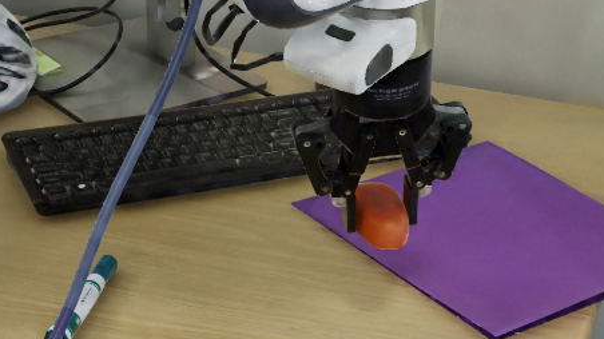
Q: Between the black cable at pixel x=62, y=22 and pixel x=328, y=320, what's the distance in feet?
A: About 2.1 feet
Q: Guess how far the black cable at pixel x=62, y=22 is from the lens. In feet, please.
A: About 5.8 feet
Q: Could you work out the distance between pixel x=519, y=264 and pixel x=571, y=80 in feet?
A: About 1.6 feet
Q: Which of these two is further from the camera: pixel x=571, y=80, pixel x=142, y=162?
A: Pixel x=571, y=80
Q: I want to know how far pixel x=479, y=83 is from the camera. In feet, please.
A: About 5.9 feet
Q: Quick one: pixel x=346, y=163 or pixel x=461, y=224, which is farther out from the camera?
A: Pixel x=461, y=224
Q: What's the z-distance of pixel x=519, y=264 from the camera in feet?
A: About 4.4 feet
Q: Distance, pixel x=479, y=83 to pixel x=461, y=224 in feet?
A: About 1.4 feet
